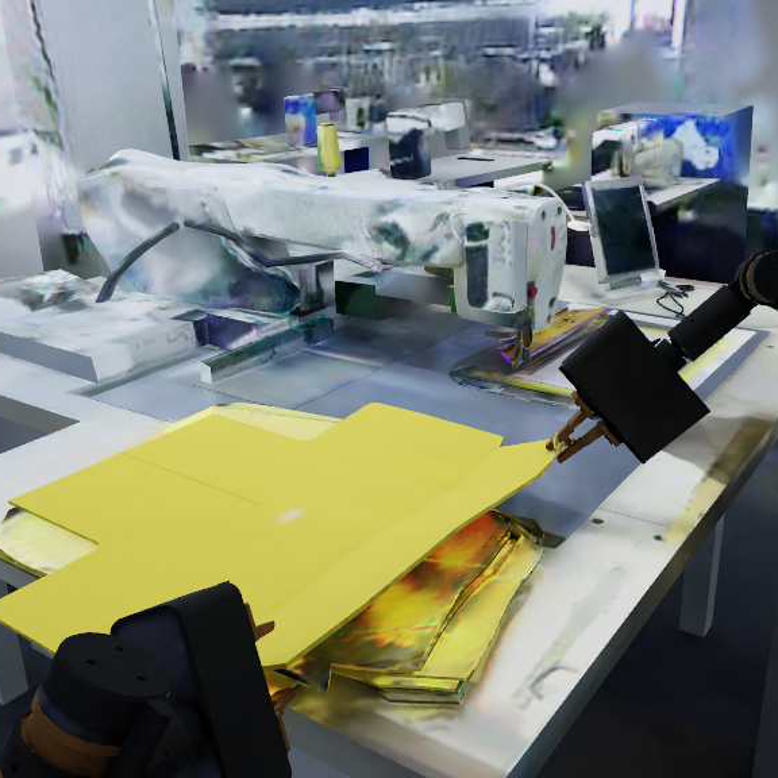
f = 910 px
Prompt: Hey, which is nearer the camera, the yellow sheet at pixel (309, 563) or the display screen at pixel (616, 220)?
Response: the yellow sheet

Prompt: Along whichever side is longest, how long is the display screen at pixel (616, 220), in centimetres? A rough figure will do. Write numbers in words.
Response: twenty-three centimetres

